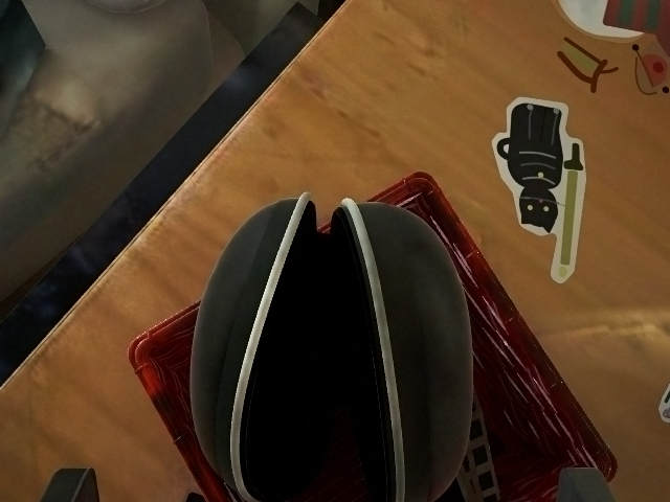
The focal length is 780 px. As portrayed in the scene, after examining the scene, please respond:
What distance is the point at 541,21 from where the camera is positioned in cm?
41.7

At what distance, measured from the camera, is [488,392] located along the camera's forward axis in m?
0.34

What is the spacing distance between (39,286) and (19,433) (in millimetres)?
577

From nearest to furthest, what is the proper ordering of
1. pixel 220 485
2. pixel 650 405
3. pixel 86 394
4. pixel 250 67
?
1. pixel 220 485
2. pixel 86 394
3. pixel 650 405
4. pixel 250 67

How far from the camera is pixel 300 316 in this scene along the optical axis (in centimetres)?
25.6

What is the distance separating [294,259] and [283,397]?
0.11m

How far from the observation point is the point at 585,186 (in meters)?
0.40

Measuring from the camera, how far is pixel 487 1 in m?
0.42

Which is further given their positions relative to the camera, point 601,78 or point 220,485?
point 601,78

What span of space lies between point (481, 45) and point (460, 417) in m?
0.25

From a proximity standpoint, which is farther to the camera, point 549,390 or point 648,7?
point 648,7

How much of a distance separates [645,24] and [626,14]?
0.038ft

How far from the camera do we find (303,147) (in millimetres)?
387

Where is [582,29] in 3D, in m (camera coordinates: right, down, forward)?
(0.132, -0.118, 0.418)

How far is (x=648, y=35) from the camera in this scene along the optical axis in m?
0.42

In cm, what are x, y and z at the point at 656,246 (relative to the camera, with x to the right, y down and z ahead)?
(16.2, -0.2, 39.4)

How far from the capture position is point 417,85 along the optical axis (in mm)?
401

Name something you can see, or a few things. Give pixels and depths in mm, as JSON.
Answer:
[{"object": "black case", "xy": [309, 294], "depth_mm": 237}]
